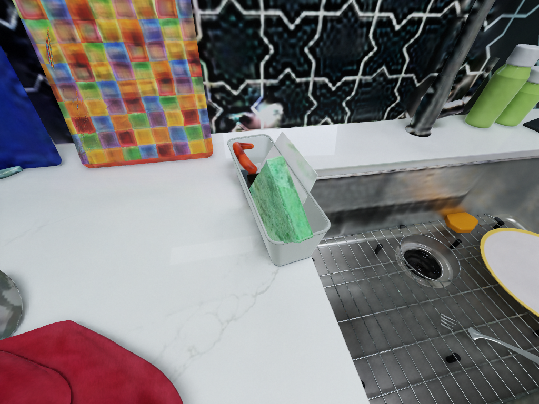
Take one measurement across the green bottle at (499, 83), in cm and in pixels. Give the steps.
Actual span ≈ 6.6 cm
Edge pixels: (491, 76), (515, 95)
Span in the image = sqrt((515 - 491)^2 + (95 - 76)^2) = 31 px
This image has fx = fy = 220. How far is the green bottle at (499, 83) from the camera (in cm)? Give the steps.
Depth = focal length * actual span / span in the image = 220 * 6.6 / 31 = 46.8 cm
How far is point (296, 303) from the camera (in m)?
0.246
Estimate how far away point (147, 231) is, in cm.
30.9
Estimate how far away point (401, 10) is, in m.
0.423
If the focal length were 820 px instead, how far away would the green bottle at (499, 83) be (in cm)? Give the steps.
Depth = focal length * actual span / span in the image = 820 * 6.6 / 31 = 174.6 cm
